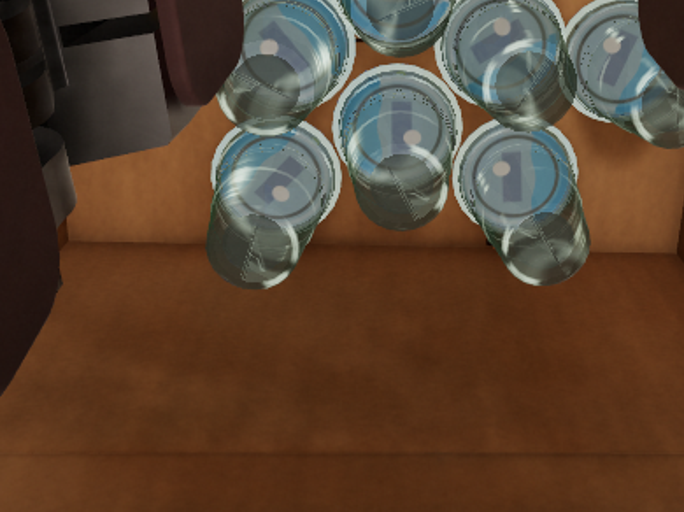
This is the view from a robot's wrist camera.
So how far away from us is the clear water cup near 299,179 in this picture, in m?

0.383

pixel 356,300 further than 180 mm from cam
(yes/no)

yes

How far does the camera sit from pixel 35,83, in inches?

3.9

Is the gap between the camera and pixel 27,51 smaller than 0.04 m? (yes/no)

no

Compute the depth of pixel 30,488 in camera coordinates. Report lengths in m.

0.289

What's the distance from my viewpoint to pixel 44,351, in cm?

36.1

